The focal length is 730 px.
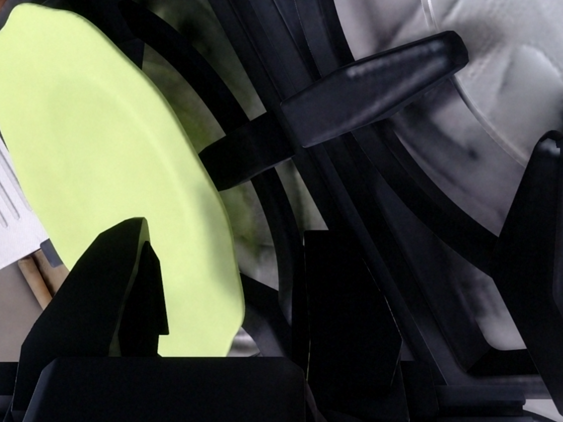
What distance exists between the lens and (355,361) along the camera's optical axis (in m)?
0.106

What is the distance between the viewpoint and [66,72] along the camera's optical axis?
17.2 centimetres

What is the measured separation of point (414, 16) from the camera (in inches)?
5.16

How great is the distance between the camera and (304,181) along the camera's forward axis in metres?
0.155

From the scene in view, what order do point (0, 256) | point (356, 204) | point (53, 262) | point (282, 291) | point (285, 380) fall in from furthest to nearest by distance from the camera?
point (0, 256), point (53, 262), point (282, 291), point (356, 204), point (285, 380)

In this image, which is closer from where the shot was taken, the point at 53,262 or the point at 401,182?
the point at 401,182

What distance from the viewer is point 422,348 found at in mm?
157

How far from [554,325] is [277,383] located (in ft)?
0.198

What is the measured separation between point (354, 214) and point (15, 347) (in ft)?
1.611

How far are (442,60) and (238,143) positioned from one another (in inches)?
2.10

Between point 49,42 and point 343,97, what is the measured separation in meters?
0.078

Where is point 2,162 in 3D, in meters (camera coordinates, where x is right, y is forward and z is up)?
(-0.119, 0.310, 0.021)

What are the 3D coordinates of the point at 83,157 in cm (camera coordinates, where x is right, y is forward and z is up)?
(-5.2, 19.2, 1.4)

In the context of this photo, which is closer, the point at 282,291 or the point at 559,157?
the point at 559,157

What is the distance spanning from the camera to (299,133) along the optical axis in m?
0.137

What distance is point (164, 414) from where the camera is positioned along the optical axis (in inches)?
2.81

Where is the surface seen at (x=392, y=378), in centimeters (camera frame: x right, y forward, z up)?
(1.6, 10.3, -2.4)

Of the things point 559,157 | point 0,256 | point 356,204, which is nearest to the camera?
point 559,157

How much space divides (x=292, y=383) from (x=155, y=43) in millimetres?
107

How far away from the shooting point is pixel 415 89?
0.377 ft

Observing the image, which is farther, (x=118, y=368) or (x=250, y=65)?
(x=250, y=65)

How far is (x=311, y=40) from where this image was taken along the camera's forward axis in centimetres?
13.1

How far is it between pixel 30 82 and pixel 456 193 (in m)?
0.112
